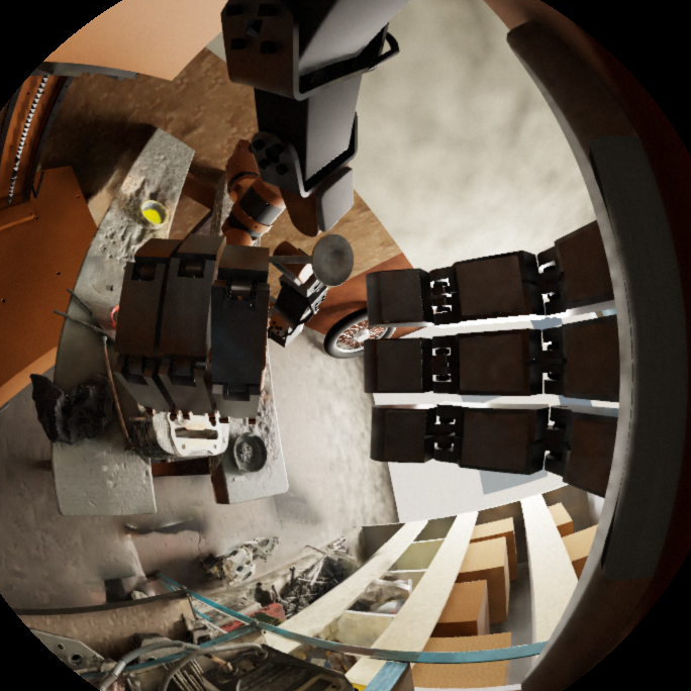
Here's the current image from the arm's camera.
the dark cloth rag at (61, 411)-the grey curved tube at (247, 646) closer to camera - The dark cloth rag.
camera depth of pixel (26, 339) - 35.5 cm.
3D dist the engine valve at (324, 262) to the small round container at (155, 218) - 62.4 cm.
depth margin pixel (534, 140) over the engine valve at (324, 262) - 70.2 cm.
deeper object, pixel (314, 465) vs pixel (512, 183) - Pixel (314, 465).
